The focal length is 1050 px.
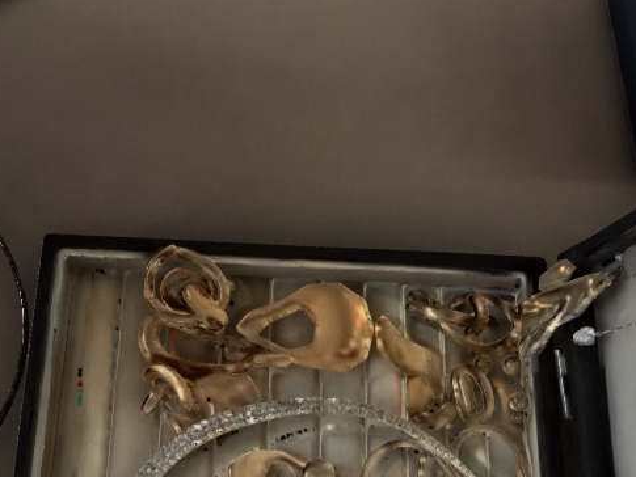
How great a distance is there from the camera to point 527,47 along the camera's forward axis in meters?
0.388

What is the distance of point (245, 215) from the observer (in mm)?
349

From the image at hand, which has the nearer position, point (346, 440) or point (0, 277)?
point (346, 440)

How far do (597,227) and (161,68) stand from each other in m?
0.161

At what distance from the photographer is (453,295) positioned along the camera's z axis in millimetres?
325

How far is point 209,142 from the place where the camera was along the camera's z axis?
35.8 centimetres

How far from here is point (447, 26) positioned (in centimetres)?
38.8

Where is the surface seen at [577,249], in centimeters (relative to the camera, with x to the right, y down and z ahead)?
(7.7, 0.3, 31.1)

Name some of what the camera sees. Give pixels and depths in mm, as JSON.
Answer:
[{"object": "gold earring", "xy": [247, 475], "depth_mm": 293}]

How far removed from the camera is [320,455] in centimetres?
30.2

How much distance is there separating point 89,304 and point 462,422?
4.55 inches

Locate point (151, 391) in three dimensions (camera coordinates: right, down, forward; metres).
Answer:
(-0.047, 0.043, 0.297)

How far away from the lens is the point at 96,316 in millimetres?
309

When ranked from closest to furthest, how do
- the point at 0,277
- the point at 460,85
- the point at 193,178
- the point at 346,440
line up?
the point at 346,440, the point at 0,277, the point at 193,178, the point at 460,85

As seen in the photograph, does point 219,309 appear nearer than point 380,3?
Yes

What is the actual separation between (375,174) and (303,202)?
0.090 feet

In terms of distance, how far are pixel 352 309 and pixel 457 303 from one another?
32mm

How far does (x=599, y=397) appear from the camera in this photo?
0.301 metres
